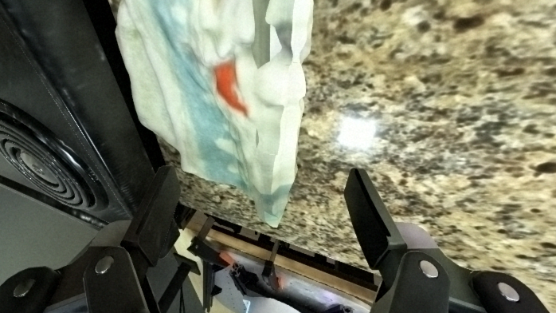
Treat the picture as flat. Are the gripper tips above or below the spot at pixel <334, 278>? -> In the picture, the gripper tips are above the spot at pixel <334, 278>.
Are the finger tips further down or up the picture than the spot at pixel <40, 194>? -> The finger tips are further up in the picture.
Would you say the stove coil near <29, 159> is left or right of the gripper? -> From what I can see, left.
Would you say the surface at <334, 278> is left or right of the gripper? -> From what I can see, right.
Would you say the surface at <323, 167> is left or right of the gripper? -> From what I can see, right.
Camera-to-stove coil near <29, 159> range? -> Close to 25.3cm.
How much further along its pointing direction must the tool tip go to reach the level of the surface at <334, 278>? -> About 7.7cm.
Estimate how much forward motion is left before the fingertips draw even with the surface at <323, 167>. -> 3.9cm along the approach axis.
